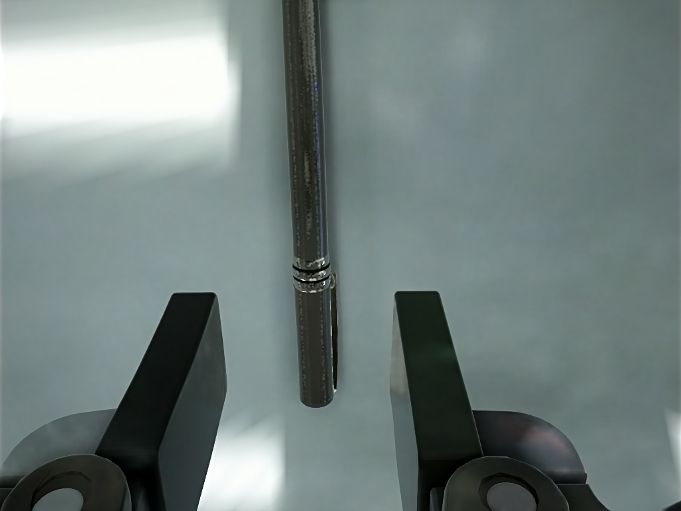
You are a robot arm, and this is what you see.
the dark pen at [310, 236]–pixel [122, 415] distance ... 9 cm
the dark pen at [310, 236] depth (from camera) ... 16 cm
pixel [76, 415] z-depth ... 8 cm
pixel [181, 374] distance to camera ... 8 cm
Distance (pixel [133, 496], pixel [409, 333]) ... 4 cm
farther object (pixel [443, 428] | pixel [439, 309]) ... pixel [439, 309]
